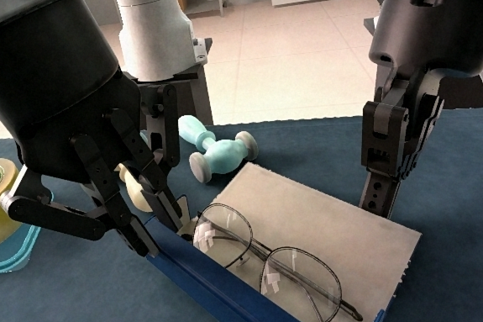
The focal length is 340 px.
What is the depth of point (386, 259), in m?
0.239
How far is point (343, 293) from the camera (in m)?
0.228
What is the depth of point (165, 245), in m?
0.244
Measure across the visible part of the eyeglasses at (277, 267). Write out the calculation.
Actual size: about 12.5 cm
Edges: (198, 211), (338, 310)
Size in pixels = sqrt((338 - 198)^2 + (310 - 211)^2) = 171 px
